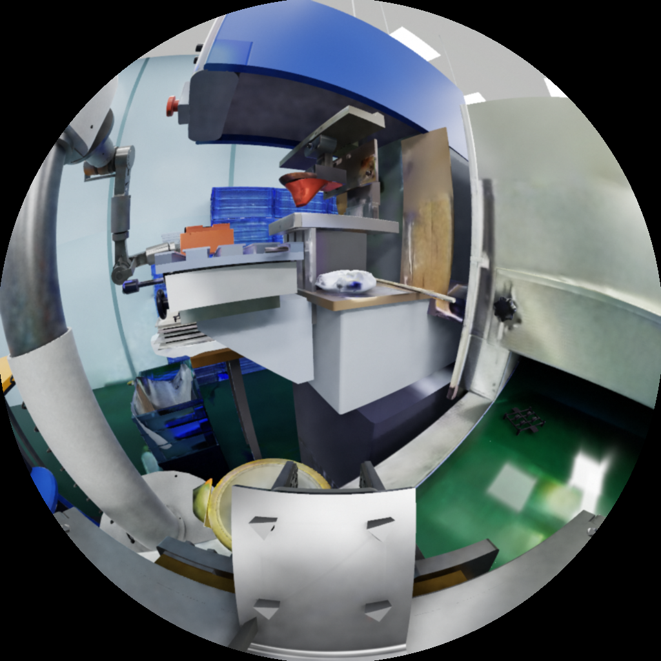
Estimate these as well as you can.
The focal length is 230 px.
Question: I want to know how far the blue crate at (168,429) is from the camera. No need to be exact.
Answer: 65 cm

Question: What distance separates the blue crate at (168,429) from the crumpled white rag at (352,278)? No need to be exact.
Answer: 84 cm

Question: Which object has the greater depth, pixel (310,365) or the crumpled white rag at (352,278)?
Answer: pixel (310,365)

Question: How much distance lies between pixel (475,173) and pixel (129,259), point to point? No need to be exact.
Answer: 101 cm

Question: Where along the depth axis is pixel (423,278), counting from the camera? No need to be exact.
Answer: 40 cm

